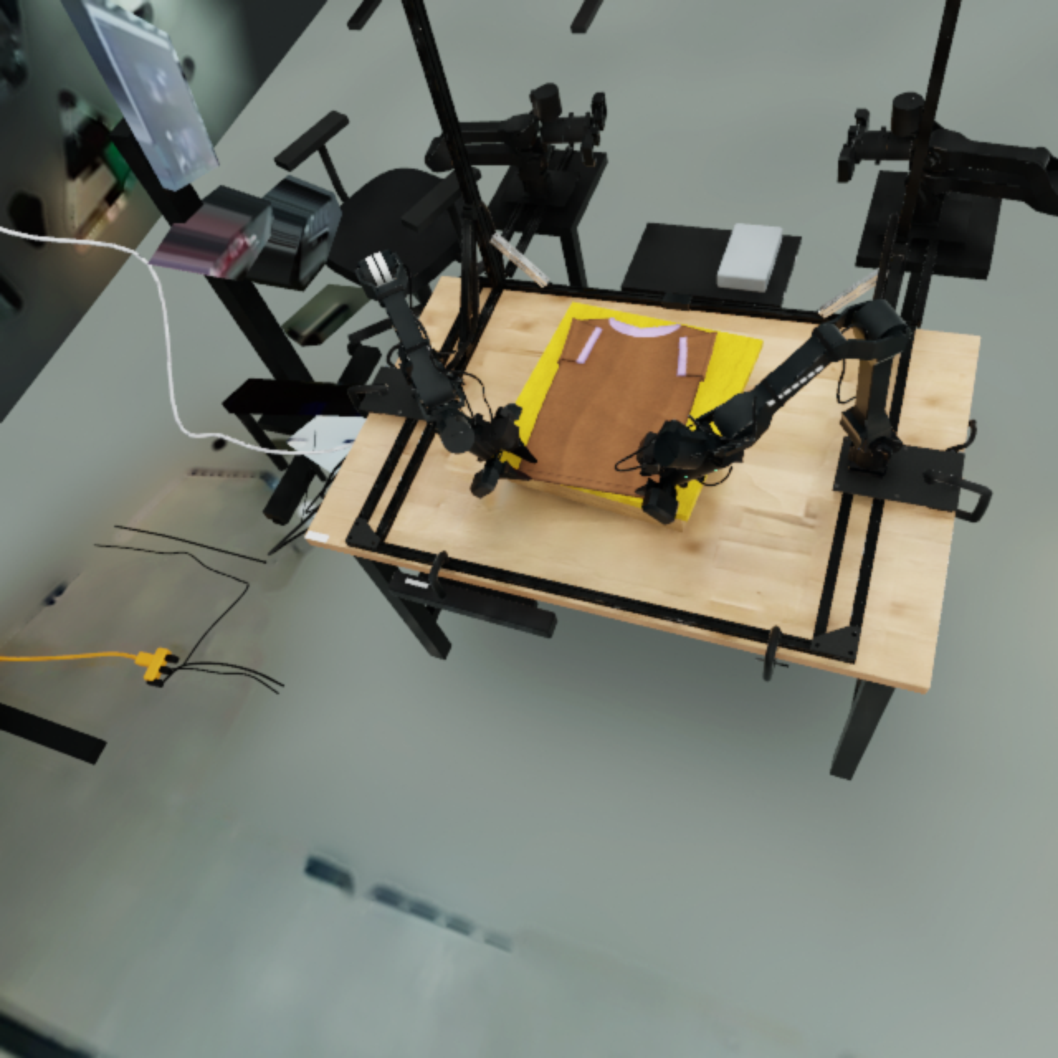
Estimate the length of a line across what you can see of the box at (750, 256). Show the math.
Physical span ≈ 11.5 cm
Endpoints: (725, 249), (773, 264)
Span in the image = sqrt((773 - 725)^2 + (264 - 249)^2) = 50 px
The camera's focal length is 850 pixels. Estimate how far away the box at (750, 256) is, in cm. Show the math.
Depth = focal length * physical span / span in the image = 850 * 11.5 / 50 = 195.5 cm
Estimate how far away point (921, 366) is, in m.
1.715
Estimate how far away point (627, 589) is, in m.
1.593
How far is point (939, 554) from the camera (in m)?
1.508
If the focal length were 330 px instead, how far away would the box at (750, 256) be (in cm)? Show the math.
Depth = focal length * physical span / span in the image = 330 * 11.5 / 50 = 75.9 cm
